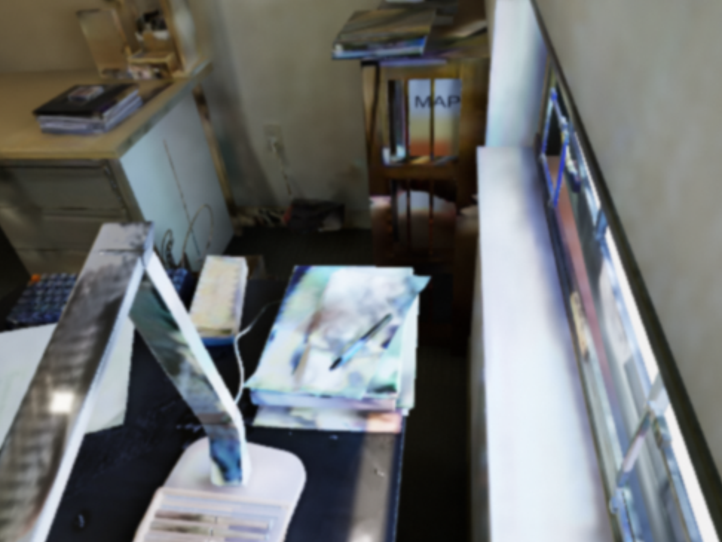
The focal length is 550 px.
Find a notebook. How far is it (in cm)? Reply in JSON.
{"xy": [382, 406], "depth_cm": 75.8}
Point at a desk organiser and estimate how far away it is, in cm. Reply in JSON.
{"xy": [159, 46], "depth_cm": 195.8}
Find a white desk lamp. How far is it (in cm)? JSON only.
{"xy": [11, 518], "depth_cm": 29.7}
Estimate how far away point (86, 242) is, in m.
1.818
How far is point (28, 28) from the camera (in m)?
2.105
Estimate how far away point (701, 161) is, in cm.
29.4
